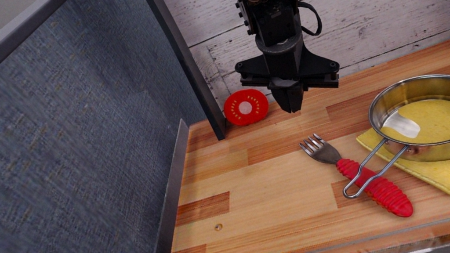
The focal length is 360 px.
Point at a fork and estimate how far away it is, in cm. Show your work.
Location: (376, 189)
Endpoints: (383, 208), (398, 188)
Span in pixels = √((398 − 383)² + (208 − 188)²) = 25 px
Physical span ≈ 2.2 cm
Distance from the camera = focal length × physical span / span in pixels = 360 × 2.2 / 25 = 31.7 cm
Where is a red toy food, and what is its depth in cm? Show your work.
Location: (251, 102)
Endpoints: (224, 112), (268, 101)
Span in pixels = √((268 − 224)² + (112 − 101)²) = 45 px
Physical span ≈ 6.0 cm
Distance from the camera = focal length × physical span / span in pixels = 360 × 6.0 / 45 = 48.0 cm
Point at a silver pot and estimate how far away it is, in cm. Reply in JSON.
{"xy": [416, 92], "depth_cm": 37.4}
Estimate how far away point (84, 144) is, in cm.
40.3
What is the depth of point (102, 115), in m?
0.456
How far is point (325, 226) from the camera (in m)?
0.323
